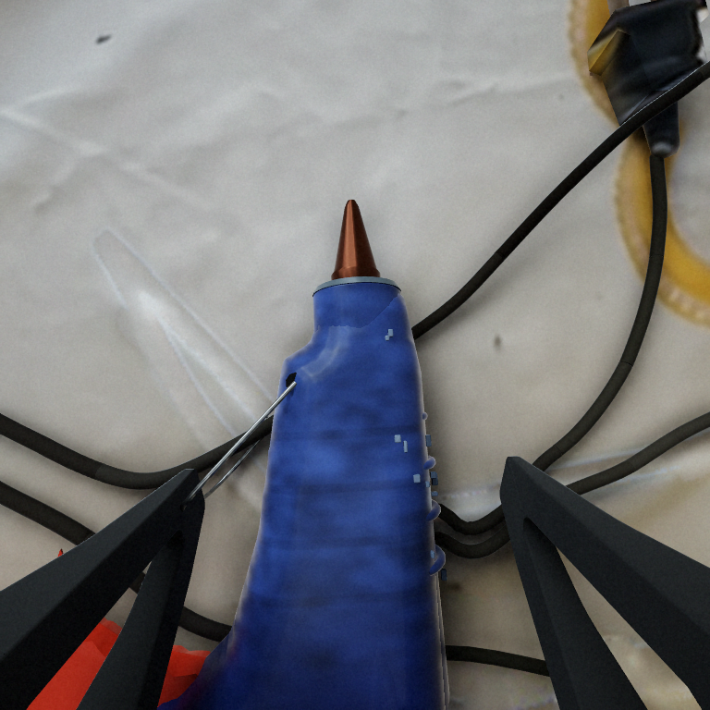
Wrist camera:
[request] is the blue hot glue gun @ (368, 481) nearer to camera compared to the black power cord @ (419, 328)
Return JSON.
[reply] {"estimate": true}
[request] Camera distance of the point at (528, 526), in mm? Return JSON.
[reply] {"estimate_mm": 98}
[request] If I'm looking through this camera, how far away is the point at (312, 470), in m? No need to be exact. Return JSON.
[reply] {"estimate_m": 0.10}
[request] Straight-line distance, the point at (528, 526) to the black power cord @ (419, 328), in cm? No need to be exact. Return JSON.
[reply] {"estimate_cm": 6}
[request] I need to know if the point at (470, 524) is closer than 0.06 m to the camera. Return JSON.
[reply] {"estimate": false}
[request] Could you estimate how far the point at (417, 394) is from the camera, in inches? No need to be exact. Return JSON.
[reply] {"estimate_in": 4}
